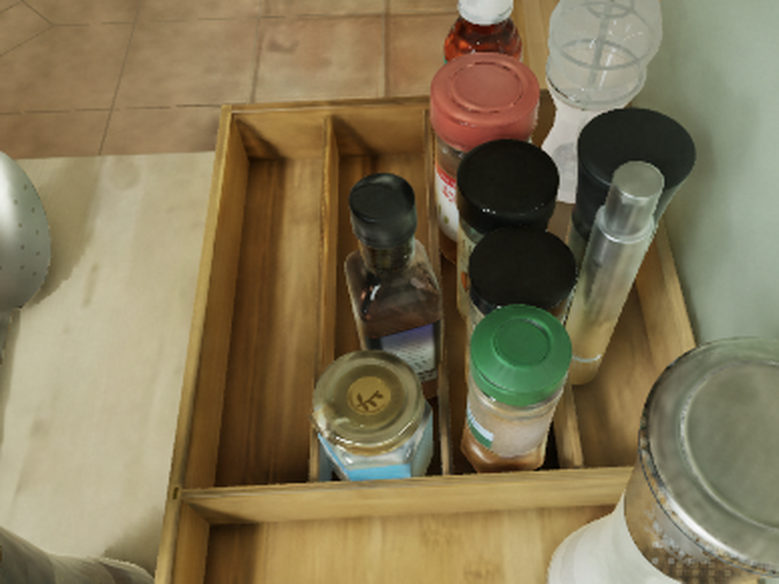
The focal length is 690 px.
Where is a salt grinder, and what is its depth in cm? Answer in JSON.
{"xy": [629, 580], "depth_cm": 25.1}
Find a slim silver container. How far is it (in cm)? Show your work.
Position in the image: (590, 311)
Edge pixels: (581, 262), (631, 282)
Apparent size = √((631 − 581)² + (282 − 262)²) = 54 px
Physical size ≈ 2.4 cm
Distance from the camera = focal length × physical size / apparent size = 690 × 2.4 / 54 = 30.7 cm
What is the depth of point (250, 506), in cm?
33.7
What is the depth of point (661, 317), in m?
0.384
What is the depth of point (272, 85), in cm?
188.9
